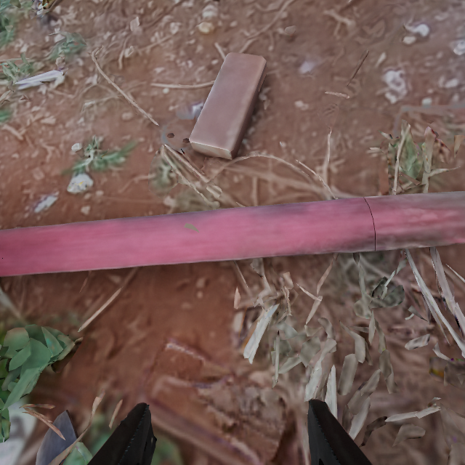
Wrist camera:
Q1. How far must the jaws travel forward to reach the level of the brick? Roughly is fine.
A1. That'd be 21 cm.

Q2. What's the sideways correction so the jaws line up with the long pinkish-red strip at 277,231? Roughly is fine.
A2. Something like 3 cm right.

Q3. fingertips to the weed at 19,346, forward component along the approach axis only? Roughly is fine.
A3. I'd say 9 cm.

Q4. which way in the cam pic up or down so the jaws face the long pinkish-red strip
A4. Direction: up.

Q5. Where's point 177,206 relative to you, gripper frame, all three ways? Roughly is fine.
A5. It's 5 cm left, 2 cm up and 18 cm forward.

Q6. The brick: how far above or below the gripper axis, as the wrist camera sees it? Roughly is fine.
A6. Just 11 cm up.

Q7. How much farther forward along the gripper's axis is point 330,136 than the fingertips? Roughly is fine.
A7. Something like 21 cm.

Q8. How far in front of the end effector tip, along its axis, is the long pinkish-red strip? Roughly is fine.
A8. Approx. 12 cm.

